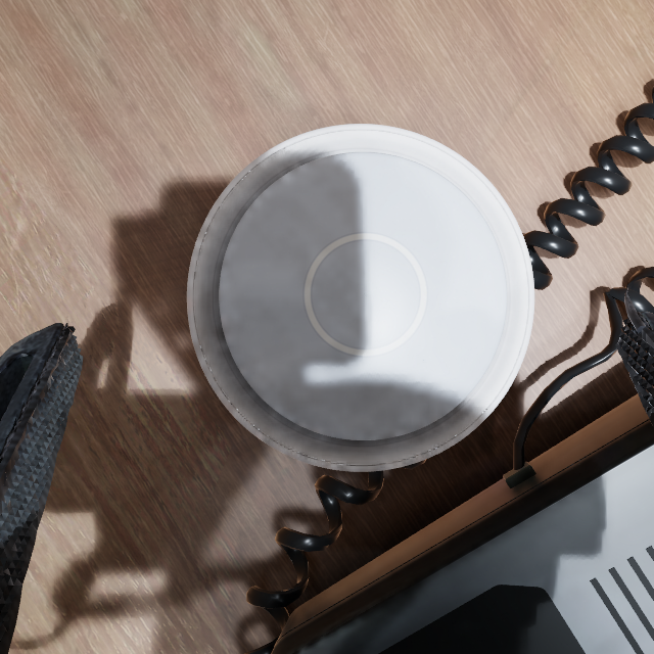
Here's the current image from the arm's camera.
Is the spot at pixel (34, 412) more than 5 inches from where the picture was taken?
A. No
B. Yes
A.
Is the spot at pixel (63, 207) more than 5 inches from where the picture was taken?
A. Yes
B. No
A.
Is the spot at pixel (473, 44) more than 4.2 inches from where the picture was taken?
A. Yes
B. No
A.
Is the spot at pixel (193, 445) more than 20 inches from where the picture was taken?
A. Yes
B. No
B.
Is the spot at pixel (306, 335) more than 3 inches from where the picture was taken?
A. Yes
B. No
A.
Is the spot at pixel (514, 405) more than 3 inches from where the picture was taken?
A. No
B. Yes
B.
